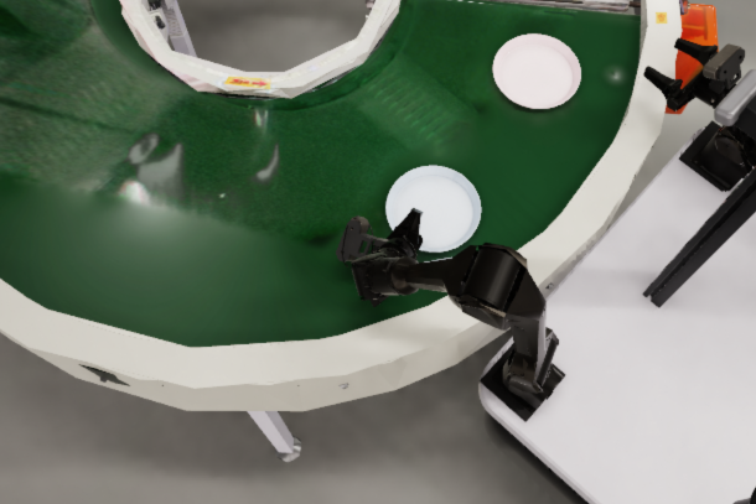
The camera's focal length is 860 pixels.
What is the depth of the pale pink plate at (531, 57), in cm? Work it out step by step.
Actual size ≈ 17.8 cm
Opposite edges: (493, 71), (580, 71)
Apparent size = 580 - 493 = 87 px
Distance from the camera = focal length × actual size / apparent size = 860 × 17.8 / 87 = 176.0 cm
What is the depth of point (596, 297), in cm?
157.6
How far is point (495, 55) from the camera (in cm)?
177.5
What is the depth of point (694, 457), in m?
1.47
